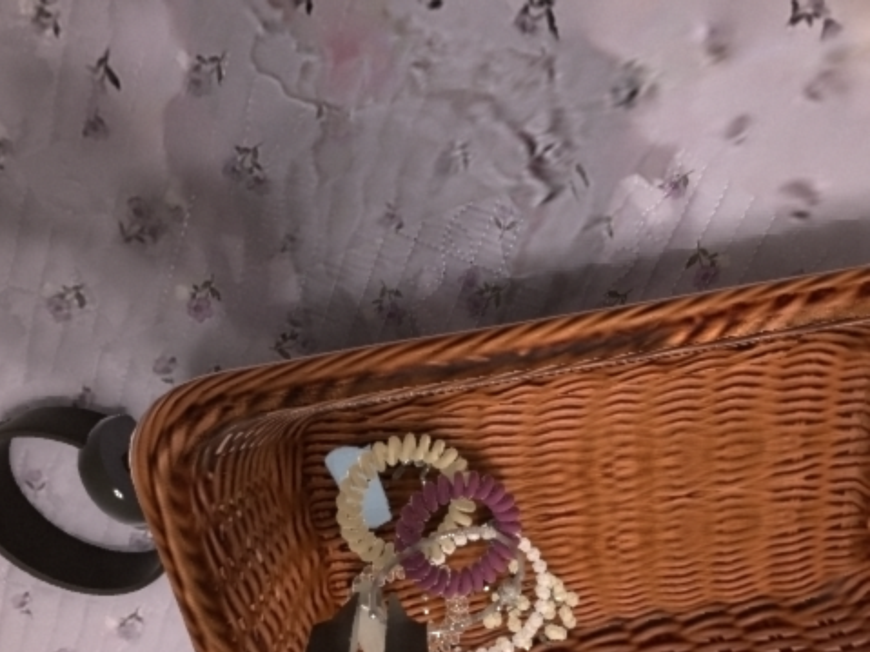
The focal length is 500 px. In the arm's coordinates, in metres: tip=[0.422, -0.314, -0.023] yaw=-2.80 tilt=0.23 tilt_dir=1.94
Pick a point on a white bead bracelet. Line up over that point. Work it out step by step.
White bead bracelet: at (543, 591)
Spot straight below the gripper: (379, 553)
Error right in the picture ≈ 0.068 m
Error up in the picture ≈ -0.009 m
Picture right, in the arm's axes = (cos(yaw), sin(yaw)) = (cos(-2.80), sin(-2.80)) = (-0.942, -0.335)
Picture up, in the arm's axes = (-sin(yaw), cos(yaw)) = (0.335, -0.942)
Move = error right × picture right + error up × picture up = 0.068 × (-0.942, -0.335) + (-0.009) × (0.335, -0.942) = (-0.067, -0.014) m
Target = tip + move = (0.422, -0.314) + (-0.067, -0.014) = (0.355, -0.328) m
Distance to move = √((-0.067)² + (-0.014)²) = 0.068 m
Already lined up (within 0.02 m)? 0.068 ≥ 0.02, so no
